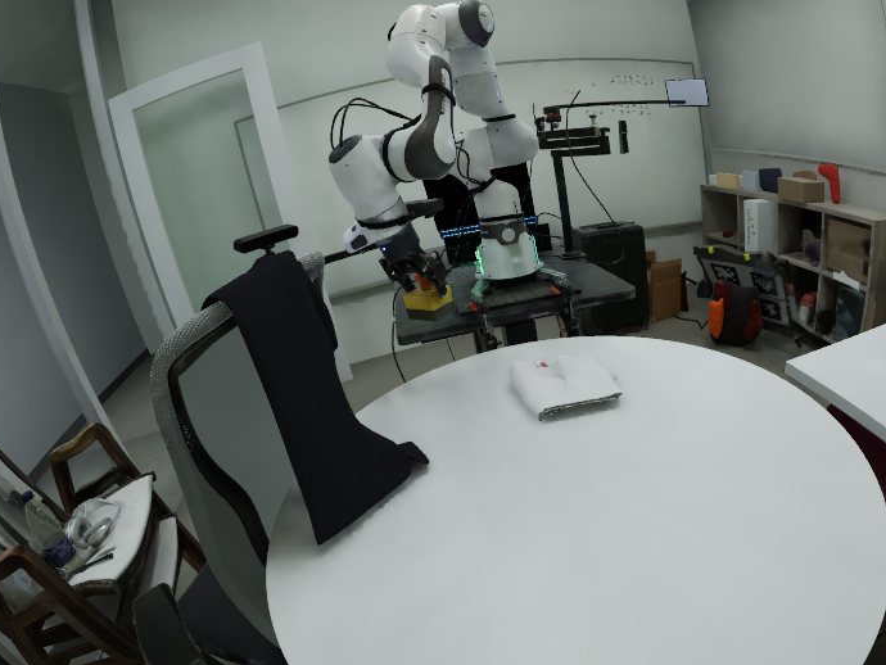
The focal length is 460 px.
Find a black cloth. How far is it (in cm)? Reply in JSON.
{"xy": [299, 385], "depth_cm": 54.0}
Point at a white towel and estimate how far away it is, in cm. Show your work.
Position in the image: (550, 376)
Opposite edges: (517, 394), (603, 368)
Apparent span = √((603 − 517)² + (394 − 368)²) = 90 px
True span ≈ 16.3 cm
Distance = focal length × true span / apparent span = 460 × 16.3 / 90 = 83.3 cm
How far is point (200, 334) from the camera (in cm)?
46.8
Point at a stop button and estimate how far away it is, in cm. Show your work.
Position in the image: (429, 301)
Opposite edges: (403, 296), (454, 301)
Apparent span = √((454 − 403)² + (301 − 296)²) = 51 px
True span ≈ 10.2 cm
Distance = focal length × true span / apparent span = 460 × 10.2 / 51 = 92.0 cm
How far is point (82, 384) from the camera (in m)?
1.493
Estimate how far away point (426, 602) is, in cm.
47.8
